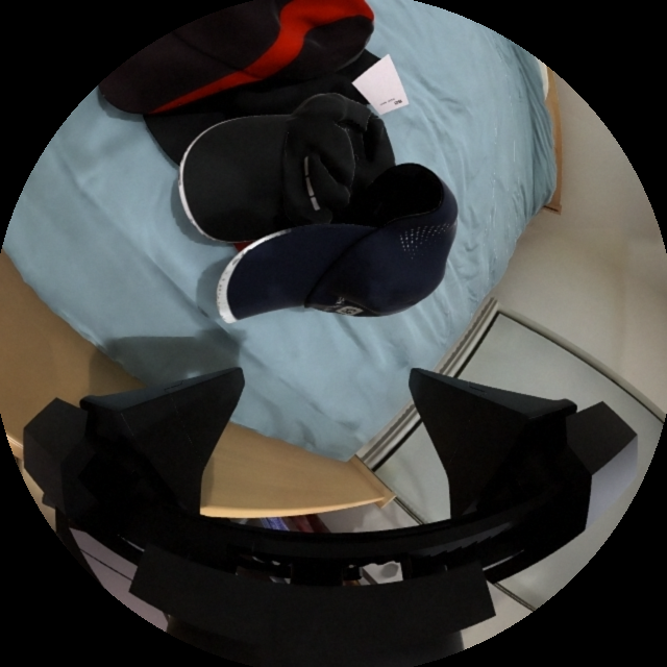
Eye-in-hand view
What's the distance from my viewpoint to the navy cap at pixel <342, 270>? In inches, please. Approx. 6.1 inches.
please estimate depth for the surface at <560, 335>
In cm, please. Approx. 91.3 centimeters.
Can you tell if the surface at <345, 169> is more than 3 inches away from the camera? Yep.
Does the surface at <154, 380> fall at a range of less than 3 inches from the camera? Nope.
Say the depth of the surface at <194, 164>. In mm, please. Approx. 122 millimeters.
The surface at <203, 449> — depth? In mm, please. Approx. 75 millimeters.
